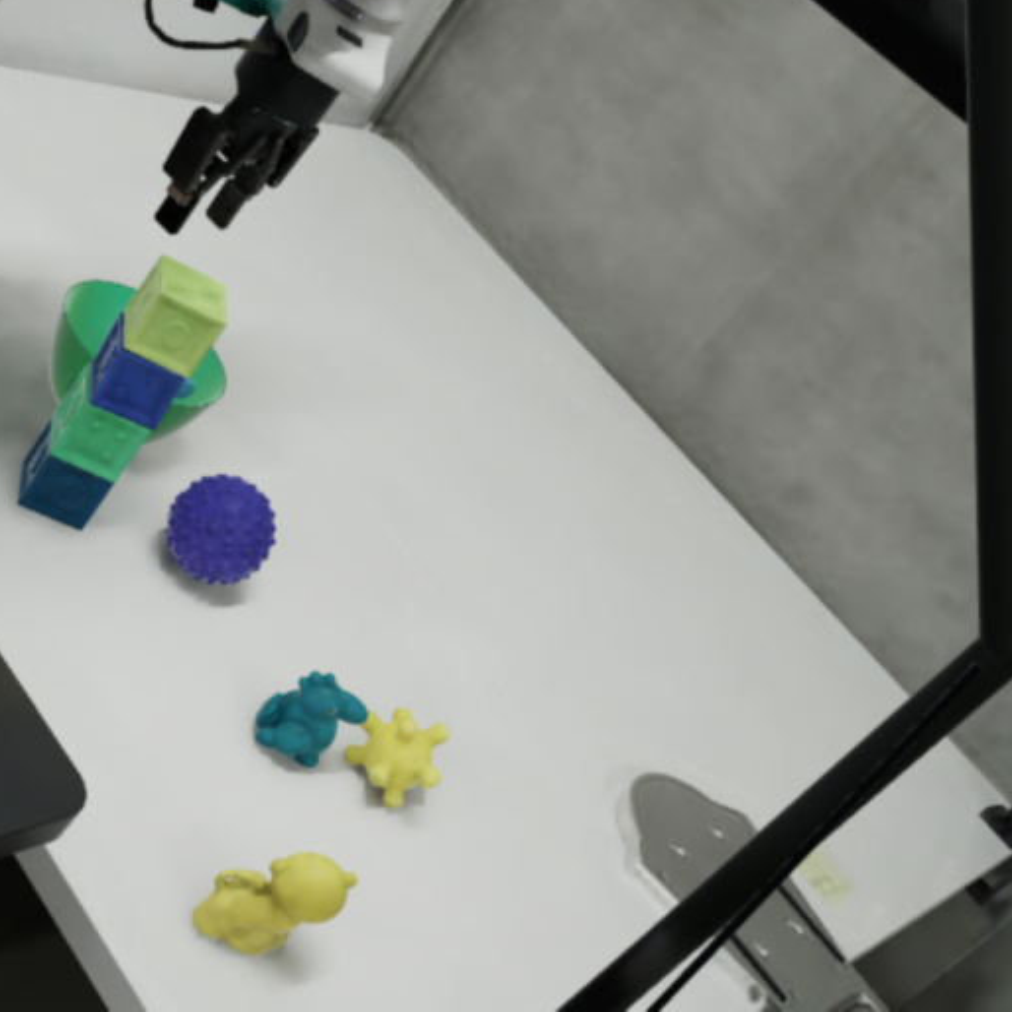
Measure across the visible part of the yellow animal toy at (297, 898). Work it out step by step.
Physical size ≈ 10.2 cm
Opposite edges: (195, 923), (356, 884)
Apparent size = √((356 - 195)² + (923 - 884)²) = 166 px
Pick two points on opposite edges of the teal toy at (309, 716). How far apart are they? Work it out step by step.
Physical size ≈ 6.3 cm
Opposite edges: (274, 747), (340, 689)
Apparent size = √((340 - 274)² + (747 - 689)²) = 88 px
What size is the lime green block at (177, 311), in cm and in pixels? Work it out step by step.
Physical size ≈ 7.5 cm
Opposite edges: (152, 362), (197, 272)
Apparent size = √((197 - 152)² + (362 - 272)²) = 101 px
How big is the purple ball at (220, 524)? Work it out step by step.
Physical size ≈ 8.4 cm
Opposite edges: (220, 474), (220, 584)
Apparent size = 584 - 474 = 110 px
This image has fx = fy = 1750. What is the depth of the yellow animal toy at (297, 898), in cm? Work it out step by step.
Depth = focal length × physical size / apparent size = 1750 × 10.2 / 166 = 107.5 cm
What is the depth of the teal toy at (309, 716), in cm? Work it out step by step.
Depth = focal length × physical size / apparent size = 1750 × 6.3 / 88 = 125.3 cm
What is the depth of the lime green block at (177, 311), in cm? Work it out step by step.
Depth = focal length × physical size / apparent size = 1750 × 7.5 / 101 = 130.0 cm
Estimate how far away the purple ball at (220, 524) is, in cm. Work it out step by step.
Depth = focal length × physical size / apparent size = 1750 × 8.4 / 110 = 133.6 cm
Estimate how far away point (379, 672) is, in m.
1.405
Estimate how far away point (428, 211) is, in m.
2.260
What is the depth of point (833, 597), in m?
2.001
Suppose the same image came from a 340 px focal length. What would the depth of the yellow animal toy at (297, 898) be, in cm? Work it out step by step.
Depth = focal length × physical size / apparent size = 340 × 10.2 / 166 = 20.9 cm
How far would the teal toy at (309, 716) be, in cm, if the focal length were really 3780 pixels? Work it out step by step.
Depth = focal length × physical size / apparent size = 3780 × 6.3 / 88 = 270.6 cm
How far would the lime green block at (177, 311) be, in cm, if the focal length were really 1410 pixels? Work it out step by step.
Depth = focal length × physical size / apparent size = 1410 × 7.5 / 101 = 104.7 cm
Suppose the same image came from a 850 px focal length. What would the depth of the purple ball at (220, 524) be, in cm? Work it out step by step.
Depth = focal length × physical size / apparent size = 850 × 8.4 / 110 = 64.9 cm
